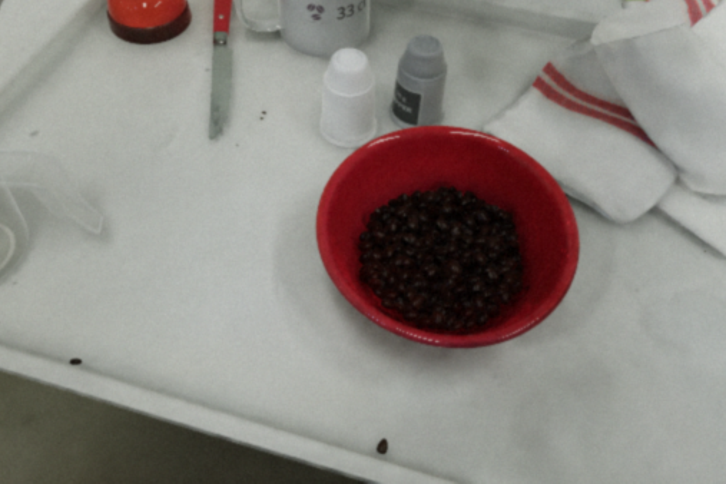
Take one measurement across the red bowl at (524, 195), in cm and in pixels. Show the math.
Actual span ≈ 16.1 cm
Edges: (321, 194), (574, 278)
Apparent span = √((574 - 321)² + (278 - 194)²) = 267 px
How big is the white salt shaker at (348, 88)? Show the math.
Actual span ≈ 7.9 cm
Edges: (348, 48), (348, 148)
Apparent span = 148 - 48 = 100 px
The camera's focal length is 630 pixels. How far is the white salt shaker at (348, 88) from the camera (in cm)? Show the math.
Depth = focal length × actual span / apparent span = 630 × 7.9 / 100 = 49.8 cm
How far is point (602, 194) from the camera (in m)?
0.464
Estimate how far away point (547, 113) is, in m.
0.522
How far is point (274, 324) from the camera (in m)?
0.395
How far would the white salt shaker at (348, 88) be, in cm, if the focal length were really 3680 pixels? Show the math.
Depth = focal length × actual span / apparent span = 3680 × 7.9 / 100 = 290.7 cm
